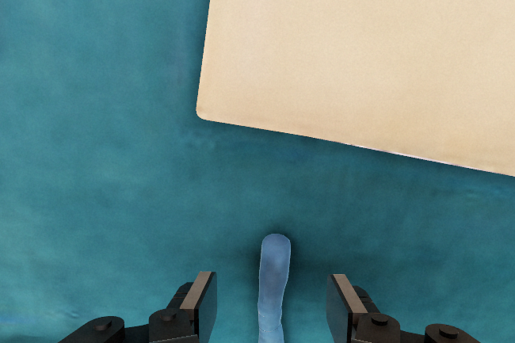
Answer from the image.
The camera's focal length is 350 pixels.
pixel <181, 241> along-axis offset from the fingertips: 4.8 cm
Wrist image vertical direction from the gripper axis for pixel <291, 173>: up
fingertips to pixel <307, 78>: 1.5 cm right, 9.4 cm up, 1.9 cm forward
